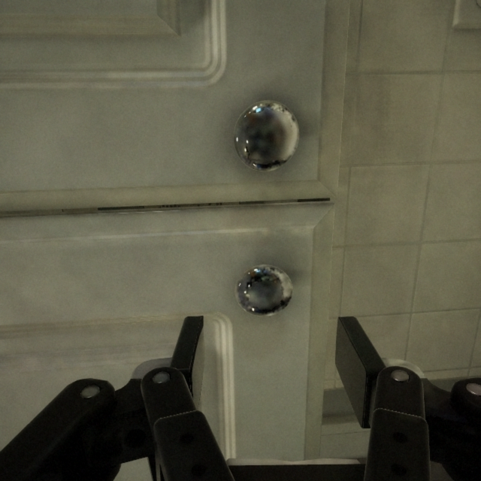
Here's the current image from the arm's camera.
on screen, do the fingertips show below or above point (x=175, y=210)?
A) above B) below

B) below

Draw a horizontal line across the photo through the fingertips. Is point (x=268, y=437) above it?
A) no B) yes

A) no

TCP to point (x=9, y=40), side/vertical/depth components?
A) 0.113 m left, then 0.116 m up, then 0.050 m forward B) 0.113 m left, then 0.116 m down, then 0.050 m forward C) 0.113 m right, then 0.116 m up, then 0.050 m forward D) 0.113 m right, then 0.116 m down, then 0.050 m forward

A) 0.113 m left, then 0.116 m up, then 0.050 m forward

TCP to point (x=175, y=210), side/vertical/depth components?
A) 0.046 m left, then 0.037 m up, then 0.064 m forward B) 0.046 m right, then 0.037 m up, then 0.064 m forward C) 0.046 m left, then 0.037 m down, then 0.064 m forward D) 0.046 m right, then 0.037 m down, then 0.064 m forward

A) 0.046 m left, then 0.037 m up, then 0.064 m forward

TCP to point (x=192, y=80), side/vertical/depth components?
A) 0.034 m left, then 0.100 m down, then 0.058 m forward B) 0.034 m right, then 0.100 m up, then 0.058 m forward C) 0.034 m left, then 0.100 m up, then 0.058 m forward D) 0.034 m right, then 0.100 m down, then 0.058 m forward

C) 0.034 m left, then 0.100 m up, then 0.058 m forward

